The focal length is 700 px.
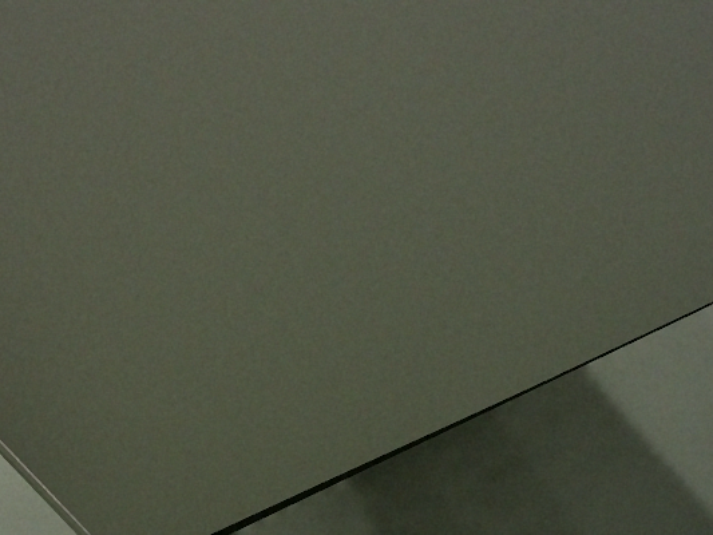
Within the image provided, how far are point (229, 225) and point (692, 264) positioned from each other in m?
0.740

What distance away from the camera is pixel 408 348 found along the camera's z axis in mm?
917

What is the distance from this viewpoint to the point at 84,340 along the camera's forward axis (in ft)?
2.291

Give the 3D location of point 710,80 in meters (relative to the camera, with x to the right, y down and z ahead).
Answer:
(0.417, -0.220, 0.833)

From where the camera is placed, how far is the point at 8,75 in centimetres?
51.8

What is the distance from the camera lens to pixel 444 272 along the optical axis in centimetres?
85.2

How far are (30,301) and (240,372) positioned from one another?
0.257 metres

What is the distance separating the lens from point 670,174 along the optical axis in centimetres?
91.2

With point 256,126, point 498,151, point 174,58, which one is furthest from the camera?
point 498,151

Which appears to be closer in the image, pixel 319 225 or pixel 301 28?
pixel 301 28

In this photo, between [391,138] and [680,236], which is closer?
[391,138]

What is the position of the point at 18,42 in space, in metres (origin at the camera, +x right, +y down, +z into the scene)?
(-0.247, -0.165, 0.507)

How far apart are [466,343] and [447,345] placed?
0.099 feet

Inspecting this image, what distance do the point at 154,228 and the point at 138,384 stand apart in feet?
0.680

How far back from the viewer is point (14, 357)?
2.220 feet

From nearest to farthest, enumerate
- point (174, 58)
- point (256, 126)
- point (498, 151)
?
point (174, 58)
point (256, 126)
point (498, 151)

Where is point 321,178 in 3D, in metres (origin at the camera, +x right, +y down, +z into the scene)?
(-0.035, -0.088, 0.693)

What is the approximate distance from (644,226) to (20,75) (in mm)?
782

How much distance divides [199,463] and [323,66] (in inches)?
21.13

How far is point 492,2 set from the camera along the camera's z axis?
64.8cm

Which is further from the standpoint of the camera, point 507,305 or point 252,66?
point 507,305

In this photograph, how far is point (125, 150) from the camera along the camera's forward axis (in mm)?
592

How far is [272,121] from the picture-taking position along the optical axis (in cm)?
63.1
